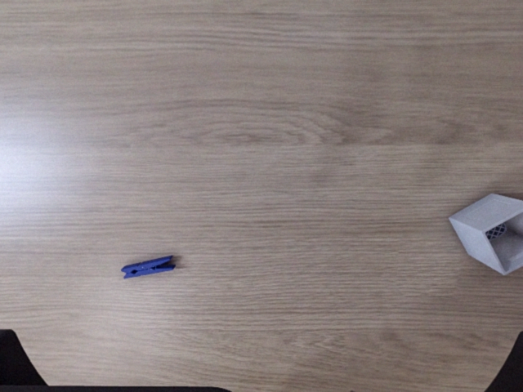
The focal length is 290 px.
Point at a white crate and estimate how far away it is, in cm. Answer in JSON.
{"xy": [471, 233], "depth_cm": 21.7}
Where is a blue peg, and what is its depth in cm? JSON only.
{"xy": [140, 269], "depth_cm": 24.9}
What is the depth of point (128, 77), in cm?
22.8
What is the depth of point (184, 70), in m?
0.226
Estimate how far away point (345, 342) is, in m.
0.265
